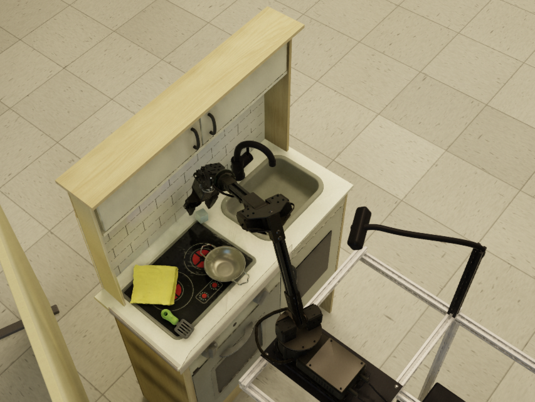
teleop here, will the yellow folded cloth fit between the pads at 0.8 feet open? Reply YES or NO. YES.
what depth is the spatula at I'd estimate 5.5 feet.
